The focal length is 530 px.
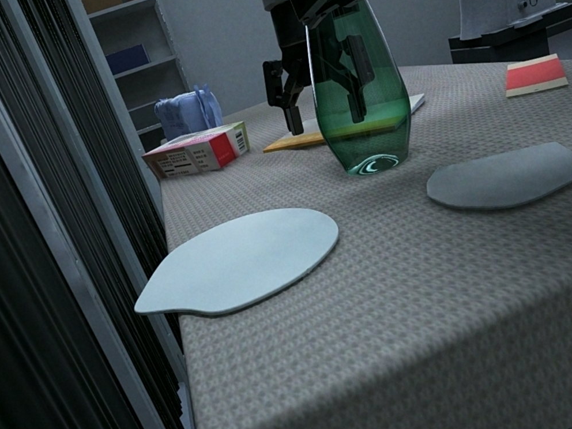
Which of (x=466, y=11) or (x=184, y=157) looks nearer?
(x=184, y=157)

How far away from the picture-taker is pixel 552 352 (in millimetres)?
285

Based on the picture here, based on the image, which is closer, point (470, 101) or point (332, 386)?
point (332, 386)

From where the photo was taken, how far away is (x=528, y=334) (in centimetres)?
27.9

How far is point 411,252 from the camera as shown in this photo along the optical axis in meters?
0.360

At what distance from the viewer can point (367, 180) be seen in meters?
0.531

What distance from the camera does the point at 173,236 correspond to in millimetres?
564

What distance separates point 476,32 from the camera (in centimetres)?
110.4

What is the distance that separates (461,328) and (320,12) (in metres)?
0.274

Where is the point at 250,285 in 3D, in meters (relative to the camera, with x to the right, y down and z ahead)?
(-0.026, 0.051, 0.381)

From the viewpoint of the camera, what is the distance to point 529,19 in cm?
106.0

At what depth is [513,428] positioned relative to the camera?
289mm

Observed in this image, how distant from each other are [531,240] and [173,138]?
84.1 centimetres

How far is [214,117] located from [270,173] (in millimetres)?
311

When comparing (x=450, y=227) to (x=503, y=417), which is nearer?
(x=503, y=417)

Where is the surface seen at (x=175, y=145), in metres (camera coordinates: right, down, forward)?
(-0.179, -0.111, 0.848)

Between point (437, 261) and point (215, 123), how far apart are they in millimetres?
672
